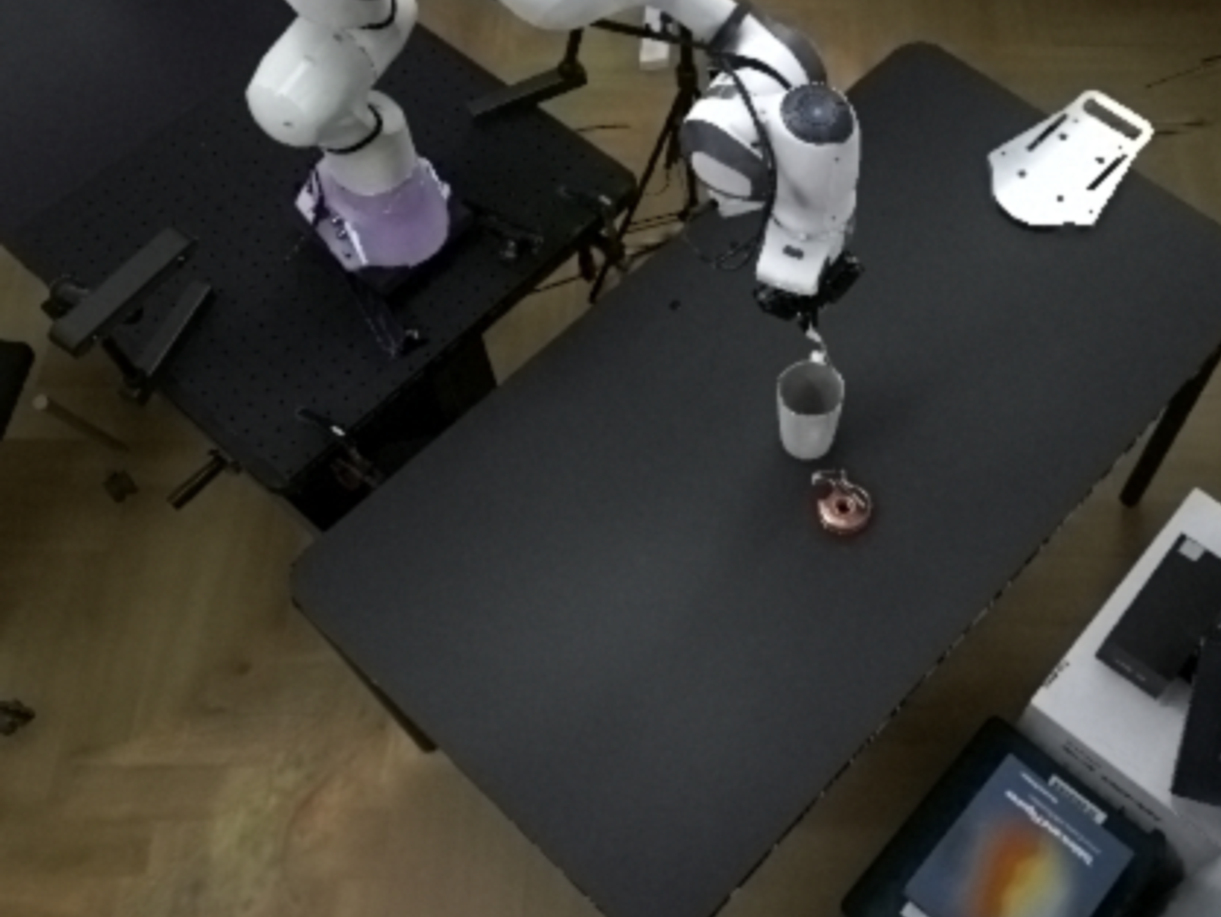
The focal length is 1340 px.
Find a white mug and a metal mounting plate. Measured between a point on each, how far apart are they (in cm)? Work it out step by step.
White mug: pixel (810, 410), depth ≈ 180.2 cm
Metal mounting plate: pixel (1044, 188), depth ≈ 198.7 cm
Difference across the image ≈ 48.7 cm
Depth difference = 198.7 − 180.2 = 18.5 cm
Total distance = √(difference across the image² + depth difference²) = √(48.7² + 18.5²) = 52.1 cm
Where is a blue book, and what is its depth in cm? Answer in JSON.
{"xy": [1006, 909], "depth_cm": 172.8}
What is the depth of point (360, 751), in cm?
235.4
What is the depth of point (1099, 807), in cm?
184.8
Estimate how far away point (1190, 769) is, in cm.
170.3
